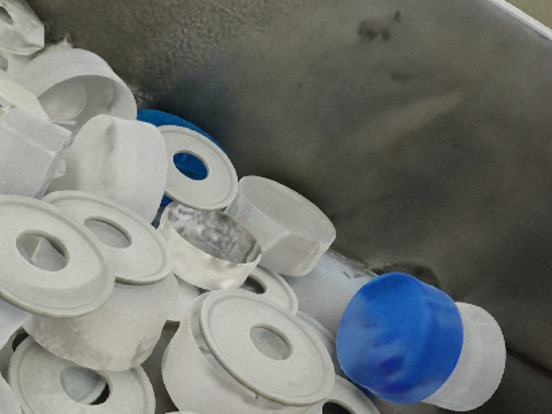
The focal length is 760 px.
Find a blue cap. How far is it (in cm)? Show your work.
Pixel: (400, 338)
Edges: (344, 310), (455, 366)
Span in the image = √((455 − 344)² + (366 − 310)²) = 124 px
Actual span ≈ 5.9 cm
Distance = focal length × actual span ÷ span in the image = 760 × 5.9 ÷ 124 = 36.2 cm
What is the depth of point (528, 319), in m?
0.473
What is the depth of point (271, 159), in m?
0.444
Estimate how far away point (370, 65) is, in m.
0.411
